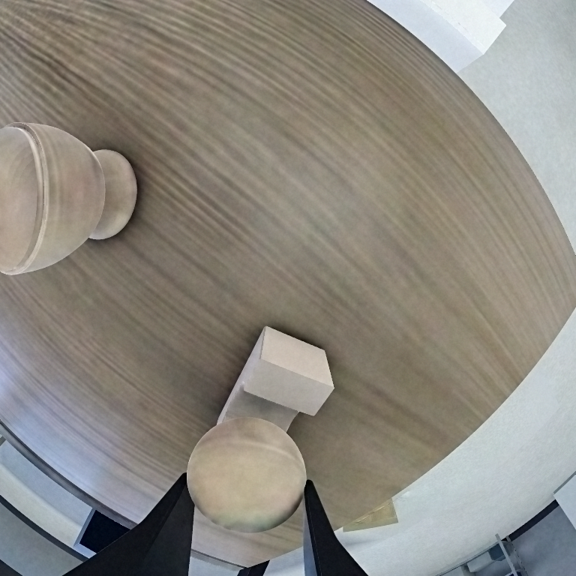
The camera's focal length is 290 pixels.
Estimate the camera's range to the light wooden egg at column 238, row 487. In centimetres, please. Round it.
Answer: Roughly 7 cm
In the actual world, pixel column 451, row 217 is how far from the light wooden egg at column 238, row 487, in centimetres? Round it.
Answer: Roughly 13 cm
what is distance of pixel column 480, row 122 to the camera
In centimetres, please. Round it.
Answer: Roughly 10 cm
